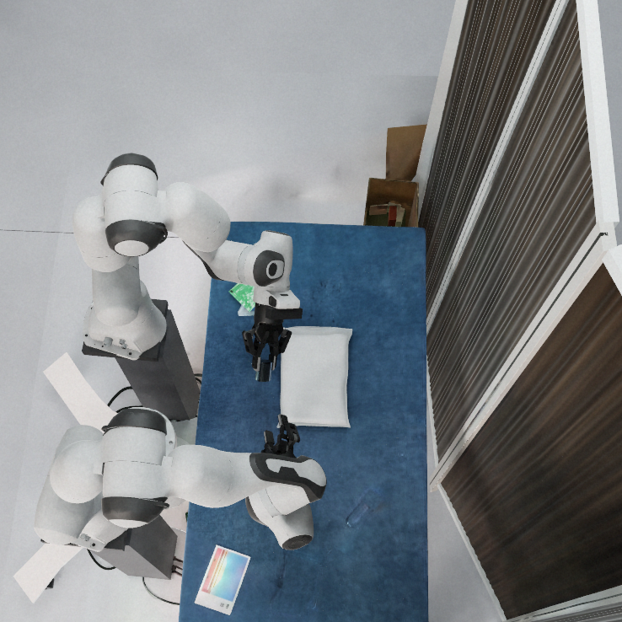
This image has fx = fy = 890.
What is the direct line distance between point x=138, y=359 and the card at x=227, y=575? A rough figure will do. -> Somewhere around 2 feet.
Tell me the distance from the viewpoint to the card at x=227, y=575. A rough figure will do. -> Close to 7 feet.
Need to know if the white bag at x=308, y=383 is further from the camera than point x=82, y=477. -> yes
